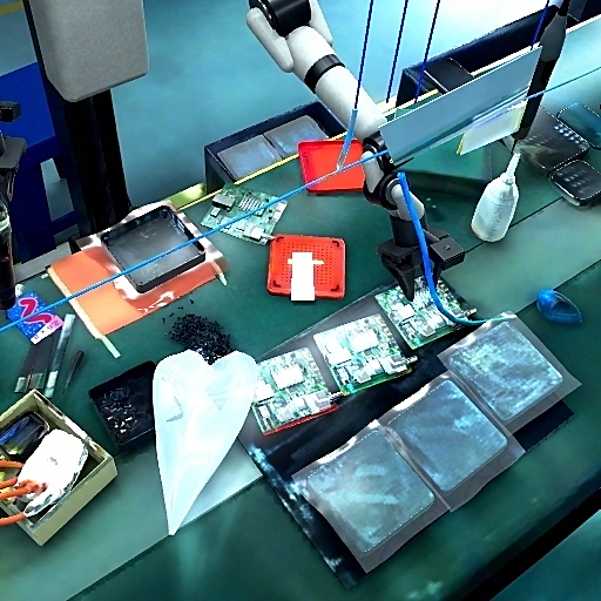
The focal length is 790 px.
| the small black parts tray at (140, 375) z-depth | 3.9 ft. |
| sensor-to-perforated cover at (324, 265) distance | 4.4 ft. |
| point-to-point distance the perforated cover at (324, 265)–the circuit board at (358, 344) | 0.5 ft. |
| point (270, 592) depth | 3.4 ft. |
| the circuit board at (358, 344) camera distance | 4.1 ft. |
| point (540, 196) camera depth | 4.8 ft. |
| point (545, 171) depth | 4.9 ft. |
| camera range to point (140, 150) | 8.3 ft. |
